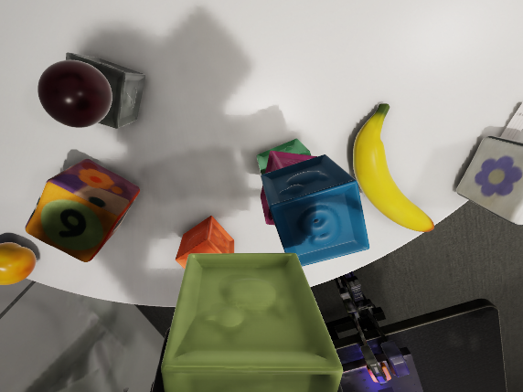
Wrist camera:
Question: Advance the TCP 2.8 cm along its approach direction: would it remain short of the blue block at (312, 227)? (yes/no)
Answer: Yes.

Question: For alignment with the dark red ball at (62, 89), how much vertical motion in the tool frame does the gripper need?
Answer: Up by 10.2 cm.

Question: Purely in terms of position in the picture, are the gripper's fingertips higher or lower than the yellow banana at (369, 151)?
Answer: Lower.

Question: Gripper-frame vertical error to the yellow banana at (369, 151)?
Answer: Up by 3.5 cm.

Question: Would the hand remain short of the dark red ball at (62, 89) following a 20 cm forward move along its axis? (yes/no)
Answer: No.

